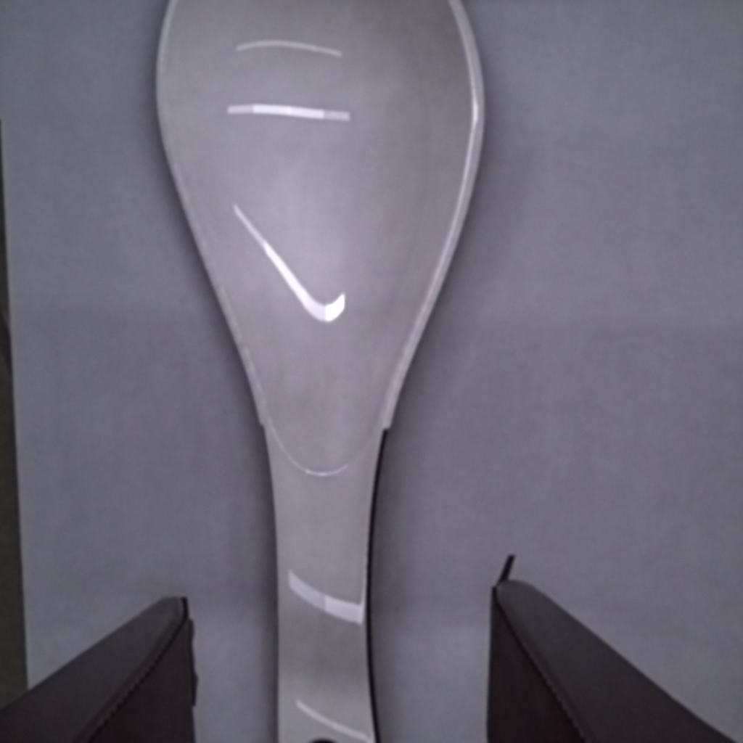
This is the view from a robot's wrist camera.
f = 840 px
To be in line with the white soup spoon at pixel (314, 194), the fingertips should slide 0.5 centimeters to the left.
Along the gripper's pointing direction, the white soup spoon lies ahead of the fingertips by 5.1 centimeters.
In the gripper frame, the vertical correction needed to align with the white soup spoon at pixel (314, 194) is 3.7 centimeters up.
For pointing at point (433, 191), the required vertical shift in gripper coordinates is up.
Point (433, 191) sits 5.8 centimeters from the gripper's fingertips.
